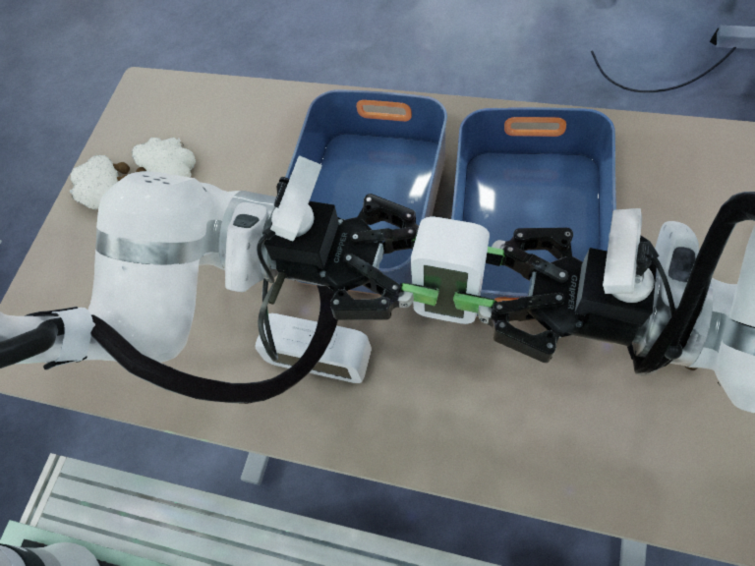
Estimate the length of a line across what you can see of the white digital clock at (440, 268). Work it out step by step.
True size ≈ 6.8 cm
Edge pixels: (411, 264), (483, 275)
Apparent size = sqrt((483 - 411)^2 + (275 - 264)^2) = 73 px
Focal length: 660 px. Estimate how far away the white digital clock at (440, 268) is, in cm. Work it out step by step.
Distance = focal length * true size / apparent size = 660 * 6.8 / 73 = 61.5 cm
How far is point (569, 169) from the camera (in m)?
0.94
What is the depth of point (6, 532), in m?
0.96
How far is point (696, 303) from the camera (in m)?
0.55
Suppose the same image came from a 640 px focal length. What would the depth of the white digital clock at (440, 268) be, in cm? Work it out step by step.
Distance = focal length * true size / apparent size = 640 * 6.8 / 73 = 59.6 cm
